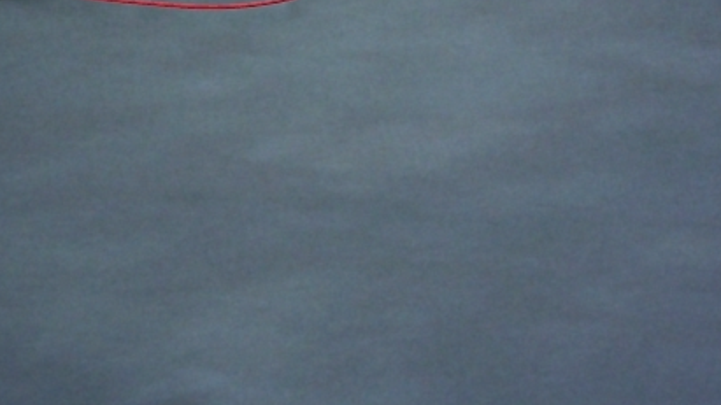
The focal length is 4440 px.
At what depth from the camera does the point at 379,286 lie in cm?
44.5

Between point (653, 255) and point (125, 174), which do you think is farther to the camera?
point (125, 174)

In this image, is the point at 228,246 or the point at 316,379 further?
the point at 228,246

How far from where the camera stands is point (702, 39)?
0.525 m

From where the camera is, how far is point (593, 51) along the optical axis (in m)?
0.523

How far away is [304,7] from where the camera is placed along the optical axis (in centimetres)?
55.1

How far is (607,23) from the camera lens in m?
0.535

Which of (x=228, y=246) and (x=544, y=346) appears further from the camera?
(x=228, y=246)

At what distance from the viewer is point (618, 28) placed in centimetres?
53.2

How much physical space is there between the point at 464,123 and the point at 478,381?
0.086 meters

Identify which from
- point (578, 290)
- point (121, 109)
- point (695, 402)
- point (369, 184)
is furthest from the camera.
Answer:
point (121, 109)

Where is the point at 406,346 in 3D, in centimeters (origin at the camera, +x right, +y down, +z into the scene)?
(0.4, 1.4, 42.7)

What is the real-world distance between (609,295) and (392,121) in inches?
2.70

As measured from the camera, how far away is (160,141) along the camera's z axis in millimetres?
499

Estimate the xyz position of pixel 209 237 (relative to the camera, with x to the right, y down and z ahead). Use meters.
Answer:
(-0.016, 0.004, 0.464)

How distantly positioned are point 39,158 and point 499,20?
0.233 ft

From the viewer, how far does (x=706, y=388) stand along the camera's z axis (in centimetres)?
41.0

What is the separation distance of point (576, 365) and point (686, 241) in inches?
1.50

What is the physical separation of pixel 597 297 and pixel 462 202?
0.036 m

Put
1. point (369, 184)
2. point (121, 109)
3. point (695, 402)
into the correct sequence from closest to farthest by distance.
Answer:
1. point (695, 402)
2. point (369, 184)
3. point (121, 109)

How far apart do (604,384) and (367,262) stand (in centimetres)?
4.6

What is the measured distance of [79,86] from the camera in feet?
1.714

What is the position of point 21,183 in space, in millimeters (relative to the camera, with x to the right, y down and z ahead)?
(-37, -2, 486)
